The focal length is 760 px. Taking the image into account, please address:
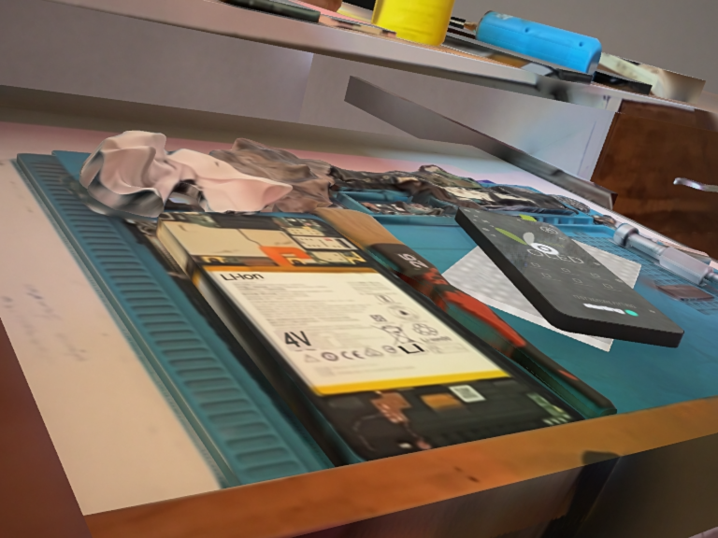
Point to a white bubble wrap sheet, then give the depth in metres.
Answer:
[495, 285], 0.401 metres

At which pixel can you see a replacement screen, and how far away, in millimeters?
(559, 276), 415 millimeters

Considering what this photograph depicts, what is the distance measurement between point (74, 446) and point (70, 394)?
0.086ft

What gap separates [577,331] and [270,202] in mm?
177

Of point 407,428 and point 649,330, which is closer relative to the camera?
point 407,428

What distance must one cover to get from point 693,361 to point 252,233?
0.749 ft

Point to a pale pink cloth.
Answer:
(123, 182)

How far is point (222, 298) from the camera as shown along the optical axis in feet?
0.96

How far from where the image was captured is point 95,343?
26.3 cm

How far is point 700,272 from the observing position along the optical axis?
1.682 ft

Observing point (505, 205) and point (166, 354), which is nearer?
point (166, 354)

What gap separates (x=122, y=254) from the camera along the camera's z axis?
1.073ft

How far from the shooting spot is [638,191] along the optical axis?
31.38 inches

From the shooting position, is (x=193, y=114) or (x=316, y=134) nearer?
(x=193, y=114)

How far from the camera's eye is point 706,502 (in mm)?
295

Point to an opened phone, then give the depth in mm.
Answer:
[387, 368], 270 mm

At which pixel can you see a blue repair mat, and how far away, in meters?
(122, 256), 0.325 meters

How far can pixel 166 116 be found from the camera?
60.9cm

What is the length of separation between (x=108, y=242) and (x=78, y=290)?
4.4 centimetres

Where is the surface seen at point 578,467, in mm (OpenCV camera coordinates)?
(65, 59, 226)

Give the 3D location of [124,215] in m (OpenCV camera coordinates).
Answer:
(-0.114, -0.026, 0.371)

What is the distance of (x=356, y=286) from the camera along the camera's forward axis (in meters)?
0.34

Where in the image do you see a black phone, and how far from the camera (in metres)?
(535, 297), 0.383 metres
